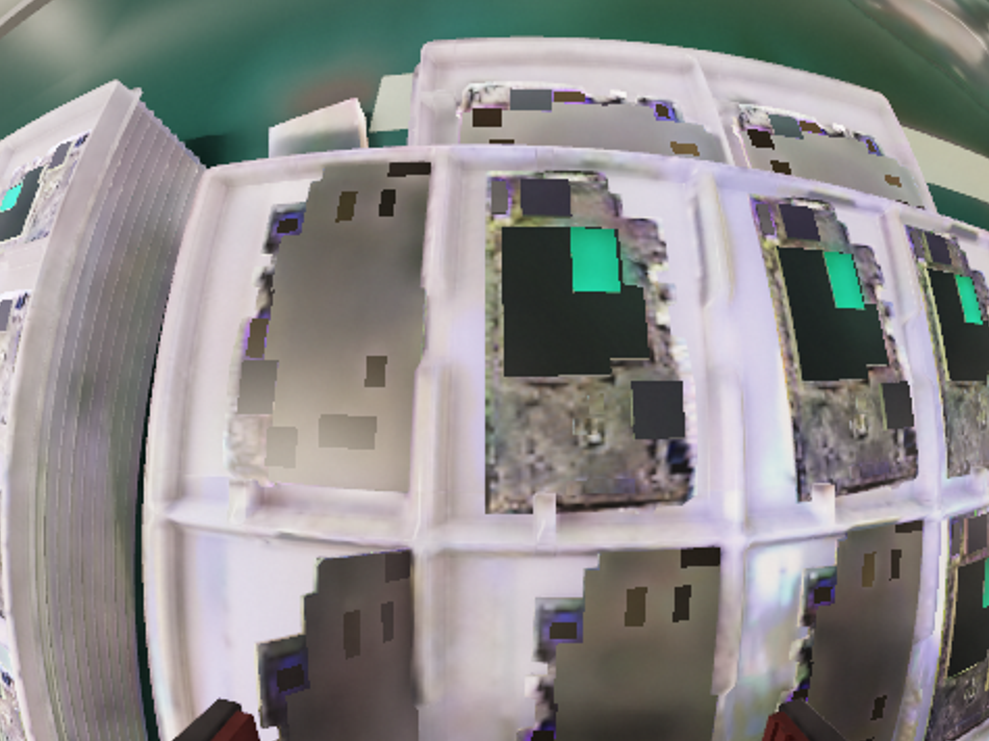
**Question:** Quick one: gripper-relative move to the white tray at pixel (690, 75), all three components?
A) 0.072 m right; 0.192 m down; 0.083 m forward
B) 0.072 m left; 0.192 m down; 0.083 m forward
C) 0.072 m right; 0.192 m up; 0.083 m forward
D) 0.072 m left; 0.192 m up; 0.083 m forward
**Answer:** C

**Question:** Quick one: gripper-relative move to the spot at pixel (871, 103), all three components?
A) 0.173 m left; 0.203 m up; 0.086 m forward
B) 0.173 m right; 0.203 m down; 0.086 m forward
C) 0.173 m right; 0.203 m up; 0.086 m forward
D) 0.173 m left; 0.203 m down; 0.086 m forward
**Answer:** C

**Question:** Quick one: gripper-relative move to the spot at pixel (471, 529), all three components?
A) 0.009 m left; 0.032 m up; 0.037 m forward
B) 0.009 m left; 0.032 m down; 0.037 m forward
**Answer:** A

